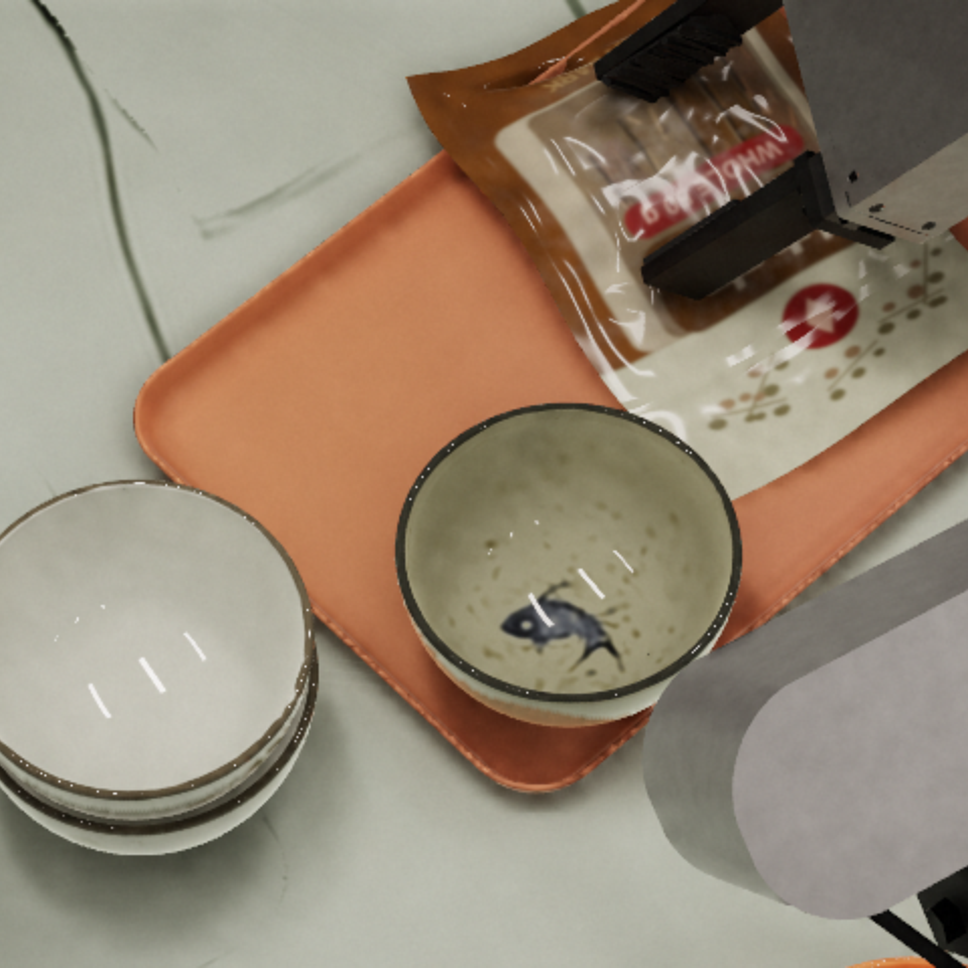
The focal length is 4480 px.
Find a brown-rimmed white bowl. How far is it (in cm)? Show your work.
Location: (101, 660)
Edge pixels: (10, 769), (257, 521)
Size in pixels = sqrt((257 - 10)^2 + (769 - 521)^2) = 350 px
Physical size ≈ 11.7 cm
Distance from the camera = focal length * physical size / size in pixels = 4480 * 11.7 / 350 = 149.8 cm
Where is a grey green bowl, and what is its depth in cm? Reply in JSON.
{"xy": [581, 521], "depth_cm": 152.8}
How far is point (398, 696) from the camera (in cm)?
151.2
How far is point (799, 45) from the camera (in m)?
1.512
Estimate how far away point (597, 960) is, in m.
1.462
